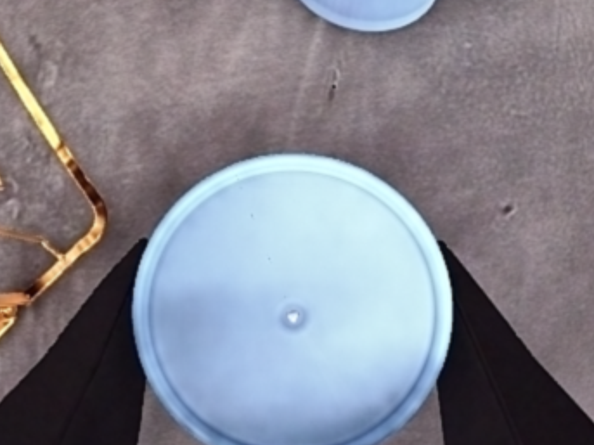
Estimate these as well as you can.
- Measure the straight-line distance from the blue cup at pixel 276,340 to the surface at 461,428. Tell me briefly.
- About 1.6 inches.
- How long would a straight line from the surface at 383,307 to the surface at 581,23 be? Tell me briefly.
- About 9.6 inches.
- Out of the surface at 383,307 and the surface at 12,61, which is closer in? Answer in a sentence.
- That would be the surface at 383,307.
